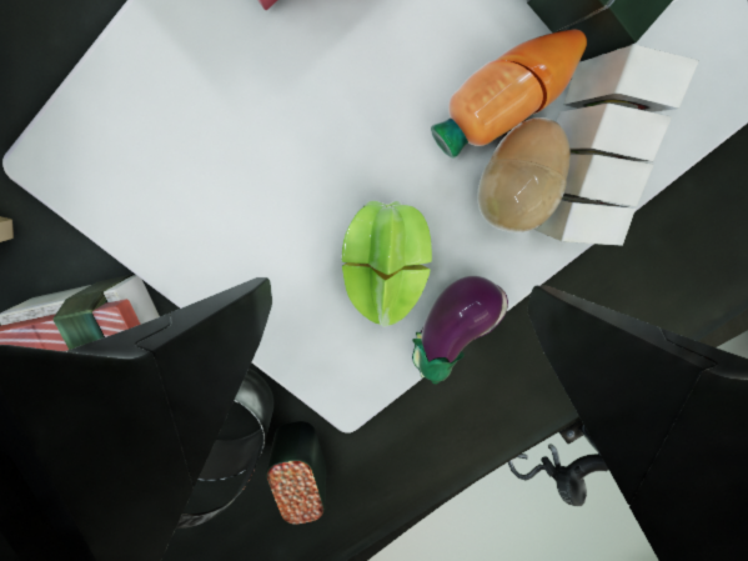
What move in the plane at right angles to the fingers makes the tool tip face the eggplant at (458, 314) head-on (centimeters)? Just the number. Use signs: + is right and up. [+4.1, -4.9]
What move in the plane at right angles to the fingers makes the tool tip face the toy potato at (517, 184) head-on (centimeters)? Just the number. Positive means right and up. [+6.1, +2.6]
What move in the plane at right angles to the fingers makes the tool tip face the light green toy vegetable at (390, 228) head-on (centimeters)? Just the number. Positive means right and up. [-0.1, +0.6]
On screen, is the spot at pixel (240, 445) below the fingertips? yes
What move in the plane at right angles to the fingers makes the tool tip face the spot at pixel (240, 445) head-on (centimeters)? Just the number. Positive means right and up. [-11.0, -17.4]
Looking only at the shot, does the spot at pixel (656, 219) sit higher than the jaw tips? yes
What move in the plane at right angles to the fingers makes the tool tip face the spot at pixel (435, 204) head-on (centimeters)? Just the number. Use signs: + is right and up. [+2.8, +0.7]
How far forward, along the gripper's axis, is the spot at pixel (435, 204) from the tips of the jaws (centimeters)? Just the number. 10.3
